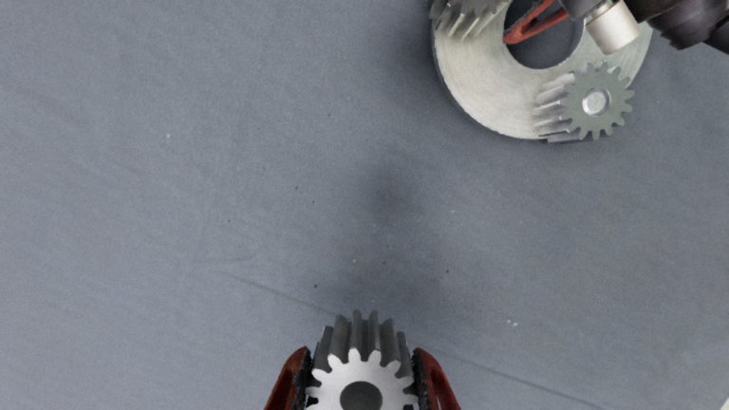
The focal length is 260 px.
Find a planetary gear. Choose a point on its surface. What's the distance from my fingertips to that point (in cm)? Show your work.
Where the fingertips would meet: pixel (362, 359), depth ≈ 11.2 cm
Planetary gear: pixel (567, 109), depth ≈ 14.4 cm
Forward = object depth - fingertip depth = 14.4 - 11.2 = 3.2 cm
Right of the fingertips ≈ 11.5 cm
Down from the fingertips ≈ -12.1 cm
Total distance = sqrt(forward^2 + right^2 + down^2) = sqrt(3.2^2 + 11.5^2 + (-12.1)^2) = 17.0 cm
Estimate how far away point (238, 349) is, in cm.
20.1
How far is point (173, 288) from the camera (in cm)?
19.3
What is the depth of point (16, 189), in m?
0.181
